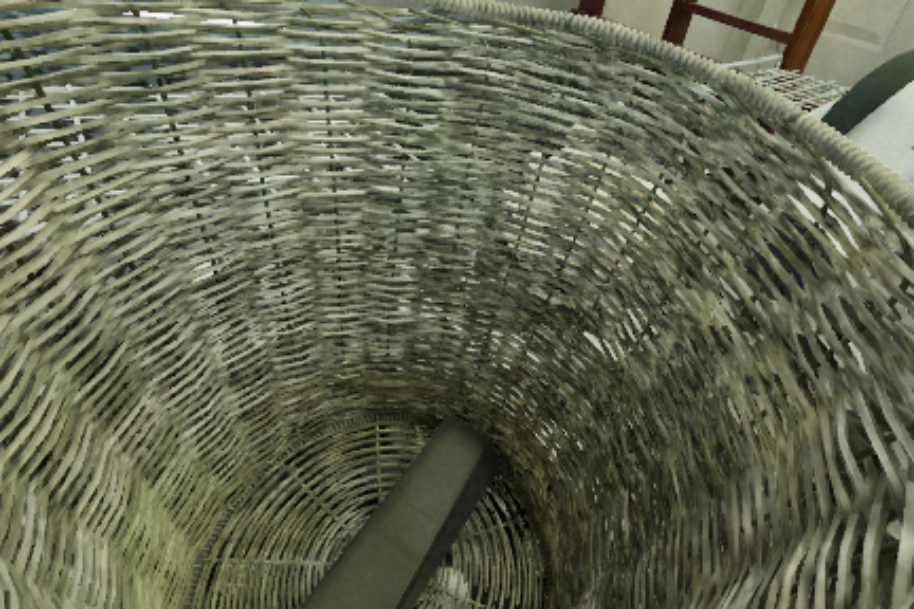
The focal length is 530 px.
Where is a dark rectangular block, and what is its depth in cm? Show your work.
Position in the image: (362, 588)
Endpoints: (352, 539), (422, 593)
Apparent span = √((422 − 352)² + (593 − 539)²) = 88 px
Physical span ≈ 4.6 cm
Distance = focal length × physical span ÷ apparent span = 530 × 4.6 ÷ 88 = 27.7 cm
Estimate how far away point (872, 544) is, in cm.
10.9
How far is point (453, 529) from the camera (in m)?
0.30
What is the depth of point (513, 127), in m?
0.25
